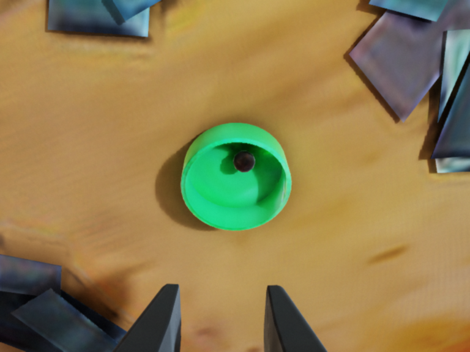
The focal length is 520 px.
Question: lateral offset of the dark scraps at column 50, row 323 from the gripper fingers? Use a full sentence.
Answer: The off-center distance of the dark scraps at column 50, row 323 from the gripper centerline is 59 mm left.

Question: how far do the fingers have to go forward to get to the dark bead
Use a full sentence.
Answer: The gripper's remaining advance to be level with the dark bead is 42 mm.

Question: Distance of the green bottle cap from the lens? Use a full sentence.
Answer: The green bottle cap appears at a camera distance of 156 mm.

Question: Which direction and how far sideways to align the fingertips with the green bottle cap? Use a full sentence.
Answer: The left-right offset of the green bottle cap with respect to the end effector is 6 mm right.

Question: Check: the spot at pixel column 357, row 281 lies to the left of the end effector? Write 1 for yes and 0 for no.
Answer: 0

Question: In this camera frame, is the dark bead above or below where the gripper is pointing, i.e. should it move up or down? Use a full sentence.
Answer: In the camera picture, the vertical way to aim at the dark bead is up.

Question: Sideways move to line up with the dark bead, please. Use a full sentence.
Answer: The horizontal offset in the image from the tool tip to the dark bead is 5 mm right.

